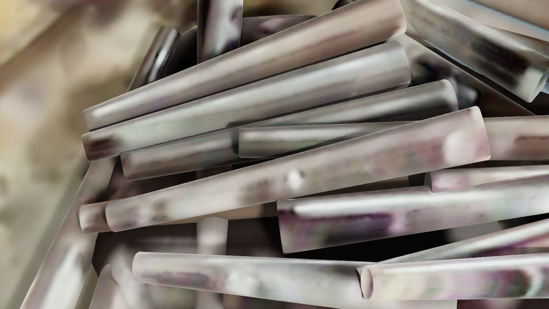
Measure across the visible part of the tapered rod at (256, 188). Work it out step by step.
Real span ≈ 16.8 cm
Edge pixels: (109, 226), (486, 131)
Span in the image = √((486 - 109)² + (226 - 131)²) = 389 px
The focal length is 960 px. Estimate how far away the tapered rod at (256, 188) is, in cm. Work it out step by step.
Distance from the camera = focal length · real span / span in the image = 960 · 16.8 / 389 = 41.5 cm
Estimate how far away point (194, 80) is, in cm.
44.8
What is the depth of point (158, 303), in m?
0.431
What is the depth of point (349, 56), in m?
0.455
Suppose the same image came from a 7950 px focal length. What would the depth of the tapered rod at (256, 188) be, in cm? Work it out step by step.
Distance from the camera = focal length · real span / span in the image = 7950 · 16.8 / 389 = 343.3 cm
